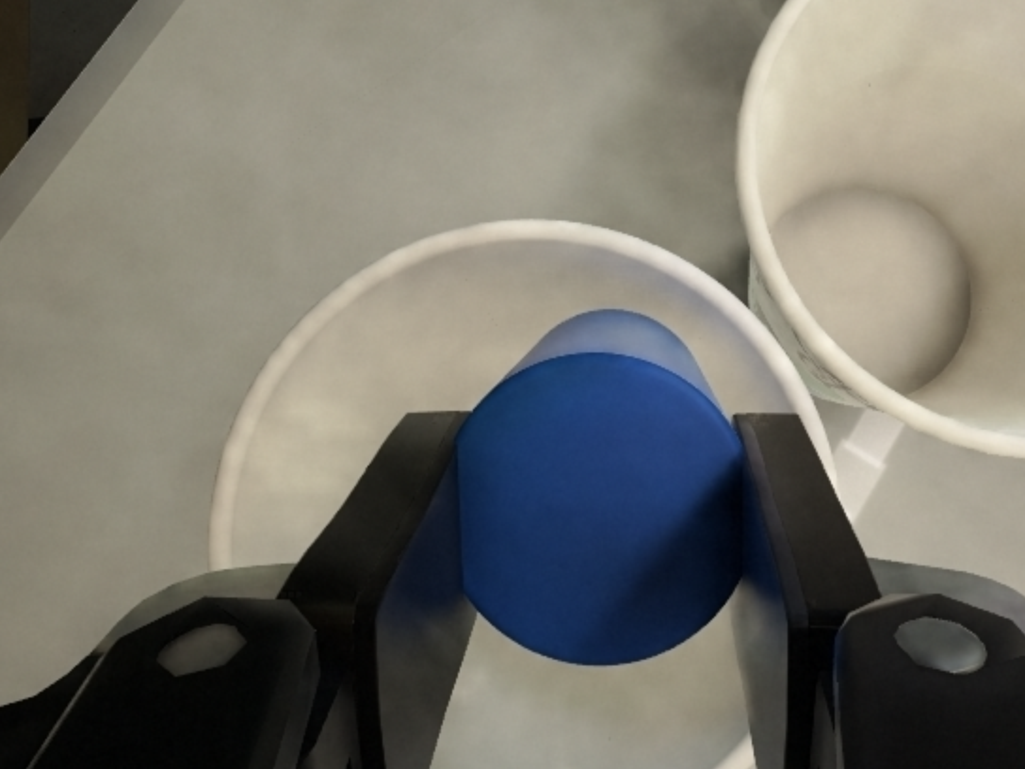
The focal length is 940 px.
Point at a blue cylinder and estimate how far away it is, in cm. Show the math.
Position in the image: (579, 519)
Opposite edges: (460, 496), (742, 479)
Apparent size = sqrt((742 - 460)**2 + (496 - 479)**2) = 283 px
Actual size ~ 2.6 cm
Depth = focal length * actual size / apparent size = 940 * 2.6 / 283 = 8.6 cm
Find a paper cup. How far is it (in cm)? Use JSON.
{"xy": [1007, 114], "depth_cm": 20.0}
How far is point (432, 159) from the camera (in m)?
0.261
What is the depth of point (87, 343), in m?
0.252
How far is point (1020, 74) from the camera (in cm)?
18.8
